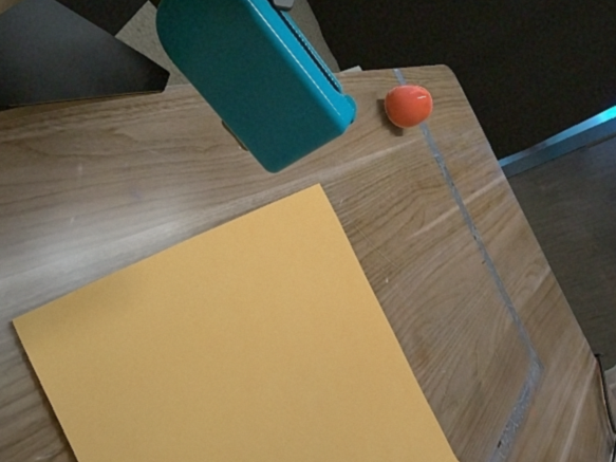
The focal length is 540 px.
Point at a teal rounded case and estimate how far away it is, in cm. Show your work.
Location: (300, 104)
Endpoints: (205, 100), (297, 27)
Size in pixels = √((297 - 205)² + (100 - 27)²) = 117 px
Actual size ≈ 5.3 cm
Depth = focal length · actual size / size in pixels = 540 · 5.3 / 117 = 24.5 cm
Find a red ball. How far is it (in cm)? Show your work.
Location: (399, 104)
Endpoints: (384, 106), (431, 106)
Size in pixels = 431 - 384 = 47 px
Actual size ≈ 5.9 cm
Depth = focal length · actual size / size in pixels = 540 · 5.9 / 47 = 67.8 cm
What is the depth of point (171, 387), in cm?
34.0
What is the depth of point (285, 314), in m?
0.44
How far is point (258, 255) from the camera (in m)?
0.44
